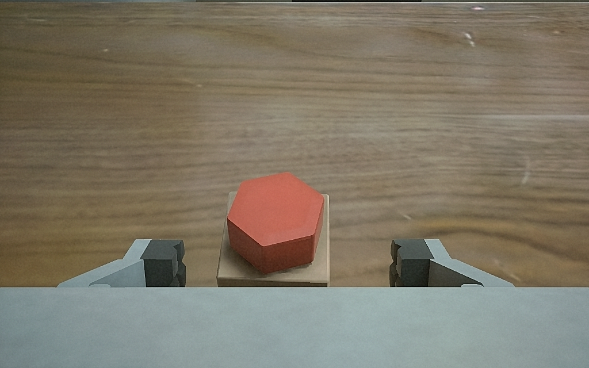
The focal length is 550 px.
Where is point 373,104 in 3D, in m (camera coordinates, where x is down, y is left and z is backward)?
(-0.040, -0.040, -0.282)

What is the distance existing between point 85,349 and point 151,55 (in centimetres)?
23.6

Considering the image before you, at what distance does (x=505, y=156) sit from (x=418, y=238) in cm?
6.7

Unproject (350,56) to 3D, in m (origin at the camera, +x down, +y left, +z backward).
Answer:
(-0.072, -0.031, -0.310)

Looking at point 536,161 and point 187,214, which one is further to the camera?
point 536,161

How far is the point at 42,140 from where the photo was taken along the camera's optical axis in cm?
26.5

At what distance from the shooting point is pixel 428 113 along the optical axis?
0.277 metres

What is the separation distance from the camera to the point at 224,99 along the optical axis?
0.285 m

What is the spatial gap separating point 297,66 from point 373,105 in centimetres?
5.1

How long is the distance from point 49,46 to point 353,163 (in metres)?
0.193

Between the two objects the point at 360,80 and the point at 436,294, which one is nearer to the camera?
the point at 436,294

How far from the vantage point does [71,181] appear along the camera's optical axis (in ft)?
0.812

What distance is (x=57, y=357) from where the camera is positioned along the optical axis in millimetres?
101

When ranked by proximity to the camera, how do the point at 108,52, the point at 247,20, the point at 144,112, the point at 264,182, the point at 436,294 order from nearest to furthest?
the point at 436,294 < the point at 264,182 < the point at 144,112 < the point at 108,52 < the point at 247,20

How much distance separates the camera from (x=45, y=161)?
256mm

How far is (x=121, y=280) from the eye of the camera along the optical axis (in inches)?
5.98

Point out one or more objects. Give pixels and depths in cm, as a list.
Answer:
- red hexagonal block (259, 227): 13.7 cm

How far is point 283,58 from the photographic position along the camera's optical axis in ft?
1.011
